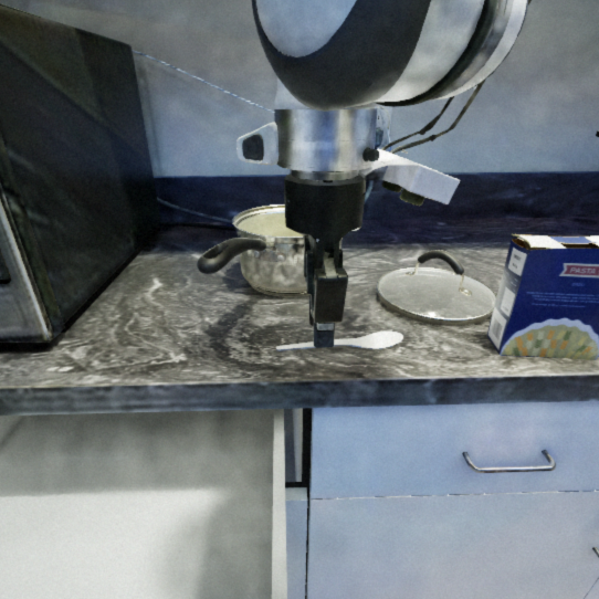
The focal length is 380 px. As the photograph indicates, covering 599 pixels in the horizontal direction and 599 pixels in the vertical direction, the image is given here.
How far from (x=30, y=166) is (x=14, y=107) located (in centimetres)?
5.7

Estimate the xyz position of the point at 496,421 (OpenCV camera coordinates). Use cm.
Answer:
(23.4, 14.6, 45.9)

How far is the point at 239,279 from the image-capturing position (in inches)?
24.87

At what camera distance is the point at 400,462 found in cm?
48.6

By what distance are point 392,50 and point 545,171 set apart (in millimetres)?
939

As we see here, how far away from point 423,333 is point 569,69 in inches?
29.30

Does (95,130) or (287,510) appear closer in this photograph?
(287,510)

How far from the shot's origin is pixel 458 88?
26.2 centimetres

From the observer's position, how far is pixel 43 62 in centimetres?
44.1

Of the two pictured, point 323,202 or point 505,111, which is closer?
point 323,202

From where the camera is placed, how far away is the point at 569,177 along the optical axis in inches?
35.95

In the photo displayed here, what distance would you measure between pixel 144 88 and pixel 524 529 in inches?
41.03

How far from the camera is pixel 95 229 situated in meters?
0.554

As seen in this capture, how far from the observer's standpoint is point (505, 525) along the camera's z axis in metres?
0.559

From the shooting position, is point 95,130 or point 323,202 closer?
point 323,202

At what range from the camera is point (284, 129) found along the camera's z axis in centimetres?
31.6

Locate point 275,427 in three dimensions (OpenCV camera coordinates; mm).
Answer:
(-28, 150, 446)
